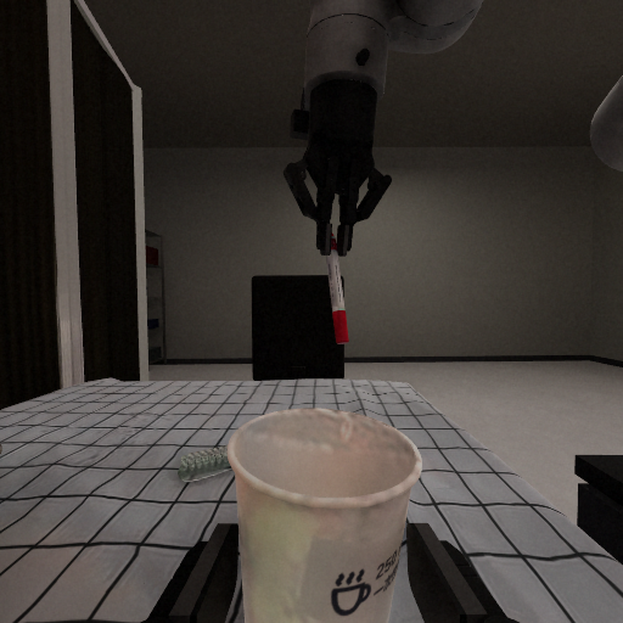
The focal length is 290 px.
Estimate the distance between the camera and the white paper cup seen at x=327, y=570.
Roughly 8.4 cm.
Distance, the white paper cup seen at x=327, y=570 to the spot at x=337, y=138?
approx 35.0 cm
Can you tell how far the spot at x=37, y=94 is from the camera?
Maybe 76.5 cm.
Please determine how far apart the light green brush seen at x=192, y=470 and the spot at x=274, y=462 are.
Approximately 18.5 cm.
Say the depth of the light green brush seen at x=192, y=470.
Roughly 27.8 cm from the viewpoint.
